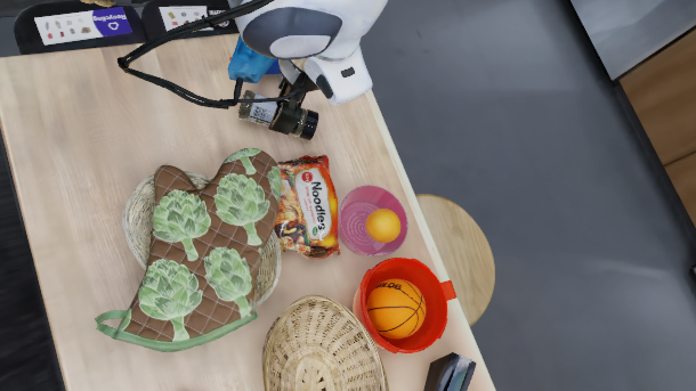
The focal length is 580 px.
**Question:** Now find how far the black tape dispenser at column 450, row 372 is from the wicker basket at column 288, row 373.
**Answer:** 24 cm

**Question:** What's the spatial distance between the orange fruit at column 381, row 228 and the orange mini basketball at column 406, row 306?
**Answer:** 13 cm

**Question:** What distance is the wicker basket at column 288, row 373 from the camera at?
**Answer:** 80 cm

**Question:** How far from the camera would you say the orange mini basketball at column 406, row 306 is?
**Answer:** 84 cm

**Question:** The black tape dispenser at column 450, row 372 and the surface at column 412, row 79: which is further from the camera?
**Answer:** the surface at column 412, row 79

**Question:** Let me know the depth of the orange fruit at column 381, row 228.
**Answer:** 91 cm

